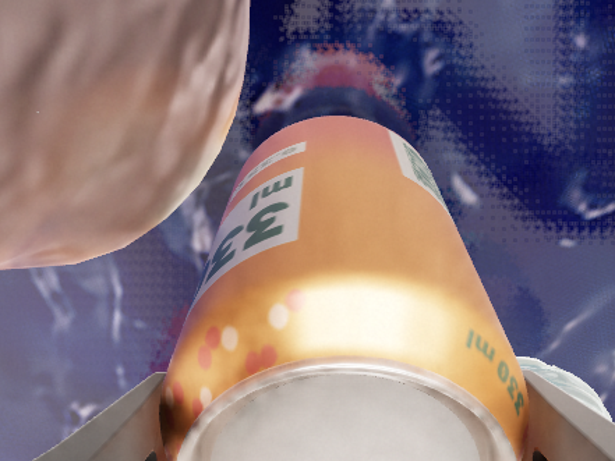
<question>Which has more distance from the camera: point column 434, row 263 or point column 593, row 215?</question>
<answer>point column 593, row 215</answer>
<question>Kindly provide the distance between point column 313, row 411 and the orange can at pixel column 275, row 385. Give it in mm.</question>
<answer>~7 mm</answer>
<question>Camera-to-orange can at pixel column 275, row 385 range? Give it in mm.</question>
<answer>~89 mm</answer>
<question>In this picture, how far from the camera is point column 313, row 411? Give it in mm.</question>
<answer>~91 mm</answer>
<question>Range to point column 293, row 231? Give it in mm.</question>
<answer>~109 mm</answer>
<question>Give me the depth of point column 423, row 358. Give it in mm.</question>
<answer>~87 mm</answer>
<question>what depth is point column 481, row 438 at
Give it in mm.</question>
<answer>~94 mm</answer>
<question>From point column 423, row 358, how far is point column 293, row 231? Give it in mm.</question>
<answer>~34 mm</answer>
